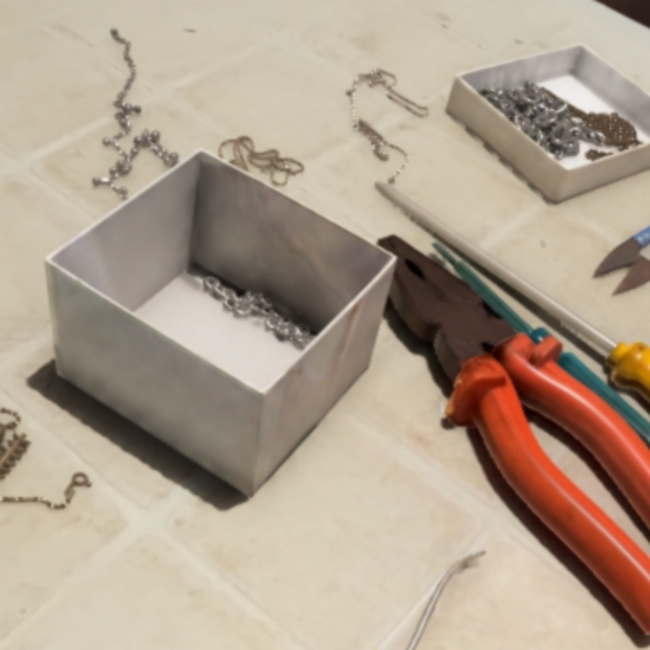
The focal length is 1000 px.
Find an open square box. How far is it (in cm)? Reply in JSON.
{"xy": [220, 415], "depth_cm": 34.1}
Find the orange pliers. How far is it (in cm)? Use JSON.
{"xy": [429, 299], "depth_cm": 42.1}
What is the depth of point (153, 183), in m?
0.37
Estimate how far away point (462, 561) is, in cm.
35.8
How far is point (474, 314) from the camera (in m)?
0.42
